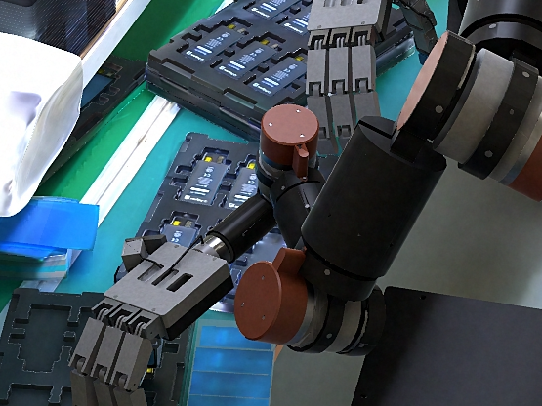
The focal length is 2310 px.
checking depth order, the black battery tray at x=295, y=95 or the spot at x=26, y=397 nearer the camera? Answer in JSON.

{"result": "spot at x=26, y=397"}

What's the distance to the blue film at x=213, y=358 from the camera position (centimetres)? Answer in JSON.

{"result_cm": 285}

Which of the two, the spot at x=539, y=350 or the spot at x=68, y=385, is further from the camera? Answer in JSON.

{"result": "spot at x=539, y=350"}

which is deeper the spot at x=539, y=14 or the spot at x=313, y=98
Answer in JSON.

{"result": "spot at x=313, y=98"}

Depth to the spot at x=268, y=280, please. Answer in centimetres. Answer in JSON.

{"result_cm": 252}

